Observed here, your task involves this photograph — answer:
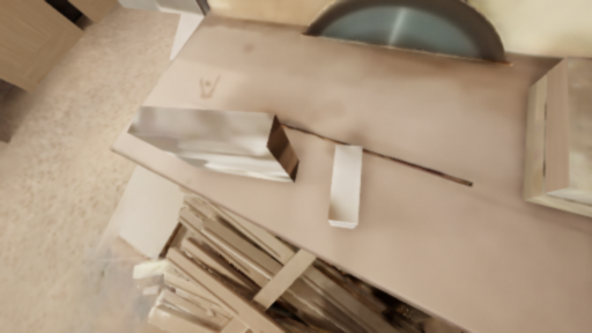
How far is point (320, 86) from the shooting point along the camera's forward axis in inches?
8.86

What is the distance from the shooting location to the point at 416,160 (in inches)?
6.94

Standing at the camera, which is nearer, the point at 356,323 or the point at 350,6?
the point at 350,6

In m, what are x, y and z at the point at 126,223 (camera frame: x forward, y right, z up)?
(1.199, -1.008, -0.341)

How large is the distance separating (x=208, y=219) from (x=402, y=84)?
0.902 meters

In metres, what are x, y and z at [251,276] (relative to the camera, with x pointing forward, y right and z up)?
(0.815, -0.180, -0.447)

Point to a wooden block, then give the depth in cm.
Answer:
(215, 149), 14.3 cm

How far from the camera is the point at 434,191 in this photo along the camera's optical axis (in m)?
0.165

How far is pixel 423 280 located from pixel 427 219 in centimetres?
4.4

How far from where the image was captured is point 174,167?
8.98 inches

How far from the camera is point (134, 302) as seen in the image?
1.050 metres

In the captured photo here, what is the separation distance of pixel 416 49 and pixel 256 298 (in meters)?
0.870

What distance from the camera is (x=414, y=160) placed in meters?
0.177

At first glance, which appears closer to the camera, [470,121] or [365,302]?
[470,121]

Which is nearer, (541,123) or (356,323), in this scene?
(541,123)

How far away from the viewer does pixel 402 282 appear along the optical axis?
148mm

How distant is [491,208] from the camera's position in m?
0.153

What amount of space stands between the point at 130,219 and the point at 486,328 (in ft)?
5.128
